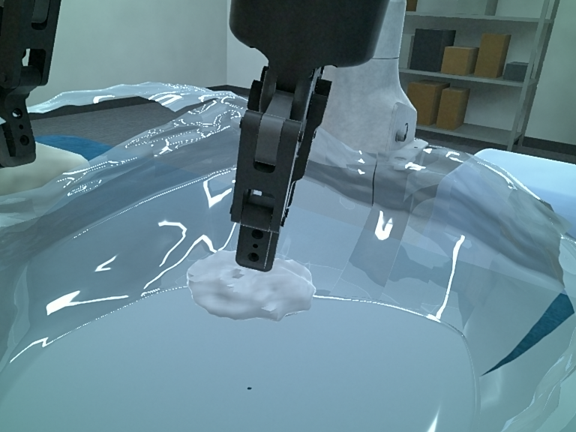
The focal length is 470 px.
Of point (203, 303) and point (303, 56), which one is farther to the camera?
point (203, 303)

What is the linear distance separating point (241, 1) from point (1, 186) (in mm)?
274

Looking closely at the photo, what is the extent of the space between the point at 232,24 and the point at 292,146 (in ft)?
0.24

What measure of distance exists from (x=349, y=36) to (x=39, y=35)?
172 mm

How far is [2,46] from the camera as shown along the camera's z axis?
252mm

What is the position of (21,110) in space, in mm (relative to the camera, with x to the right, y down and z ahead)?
(-160, -63, 281)

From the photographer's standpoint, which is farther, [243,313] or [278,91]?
[243,313]

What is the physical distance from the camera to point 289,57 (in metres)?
0.21

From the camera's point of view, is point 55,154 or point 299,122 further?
point 55,154

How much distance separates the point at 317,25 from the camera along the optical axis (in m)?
0.20

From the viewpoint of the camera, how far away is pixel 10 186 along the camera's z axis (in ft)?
1.24

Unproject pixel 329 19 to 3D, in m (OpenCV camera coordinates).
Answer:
(0.018, -0.083, 0.198)

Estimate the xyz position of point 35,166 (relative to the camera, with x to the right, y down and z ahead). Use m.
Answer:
(-0.215, -0.042, 0.400)

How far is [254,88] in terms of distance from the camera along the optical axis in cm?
23.7

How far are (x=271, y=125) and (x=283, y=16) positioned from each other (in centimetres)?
4.8

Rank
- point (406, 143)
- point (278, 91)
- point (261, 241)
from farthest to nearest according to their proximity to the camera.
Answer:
point (406, 143)
point (261, 241)
point (278, 91)

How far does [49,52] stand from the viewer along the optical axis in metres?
0.27

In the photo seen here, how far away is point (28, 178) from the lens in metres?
0.39

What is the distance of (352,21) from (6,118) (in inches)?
8.16

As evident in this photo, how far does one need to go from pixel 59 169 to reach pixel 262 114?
283 millimetres

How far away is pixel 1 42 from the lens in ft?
0.82

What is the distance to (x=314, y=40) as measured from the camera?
202mm

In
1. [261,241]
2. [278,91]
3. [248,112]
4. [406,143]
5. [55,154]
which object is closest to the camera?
[248,112]
